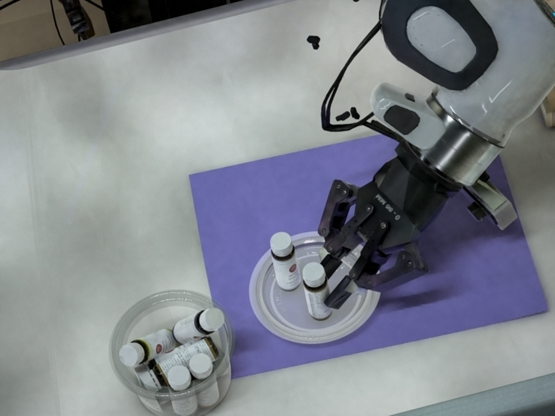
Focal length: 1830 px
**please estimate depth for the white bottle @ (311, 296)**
The white bottle @ (311, 296) appears at a camera distance of 5.9 feet.

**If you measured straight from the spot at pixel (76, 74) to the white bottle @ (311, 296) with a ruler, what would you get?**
Measured in 3D, the distance from the spot at pixel (76, 74) to the white bottle @ (311, 296) is 1.4 feet.

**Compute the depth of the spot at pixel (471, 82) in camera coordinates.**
The distance from the camera to the spot at pixel (471, 82) is 5.6 feet.

